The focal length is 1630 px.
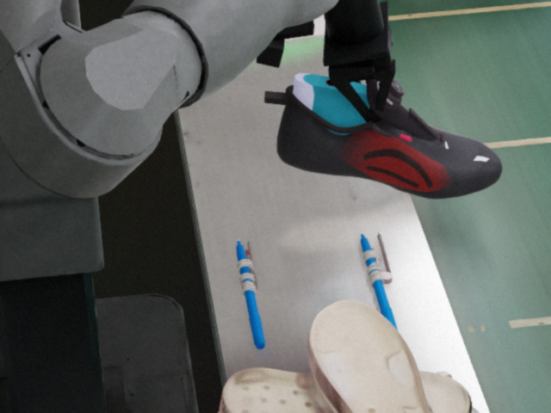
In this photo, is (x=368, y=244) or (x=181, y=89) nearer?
(x=181, y=89)

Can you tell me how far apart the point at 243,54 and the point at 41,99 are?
220 millimetres

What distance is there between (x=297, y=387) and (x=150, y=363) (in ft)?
2.900

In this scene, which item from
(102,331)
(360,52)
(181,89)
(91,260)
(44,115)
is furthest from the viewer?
(102,331)

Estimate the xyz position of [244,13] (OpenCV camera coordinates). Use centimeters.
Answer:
(-2.6, -16.3, 137.5)

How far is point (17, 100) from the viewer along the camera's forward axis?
1.231m

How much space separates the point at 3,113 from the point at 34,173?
0.052 m

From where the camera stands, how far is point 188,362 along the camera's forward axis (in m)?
2.321

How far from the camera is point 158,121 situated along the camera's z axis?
1268 mm

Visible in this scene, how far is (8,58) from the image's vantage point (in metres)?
1.231

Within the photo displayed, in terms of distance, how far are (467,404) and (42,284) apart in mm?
734

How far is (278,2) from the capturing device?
1424mm

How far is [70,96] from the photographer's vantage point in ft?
3.987

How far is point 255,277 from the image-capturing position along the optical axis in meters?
1.662

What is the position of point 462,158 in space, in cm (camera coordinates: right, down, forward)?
(19.7, -5.0, 172.1)

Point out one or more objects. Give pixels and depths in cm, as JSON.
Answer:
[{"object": "blue pen", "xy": [375, 277], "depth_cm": 165.3}]

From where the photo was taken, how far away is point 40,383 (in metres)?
2.112

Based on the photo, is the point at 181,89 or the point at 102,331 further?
the point at 102,331
